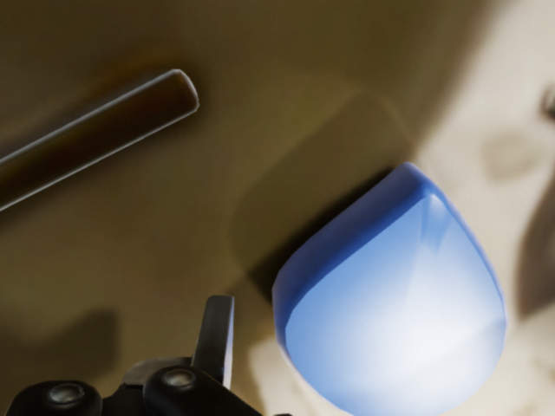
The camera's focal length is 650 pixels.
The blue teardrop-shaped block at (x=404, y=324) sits 17.5 cm from the camera.
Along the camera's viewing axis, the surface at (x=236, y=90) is 18.8 cm out.
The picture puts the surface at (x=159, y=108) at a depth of 17.5 cm.
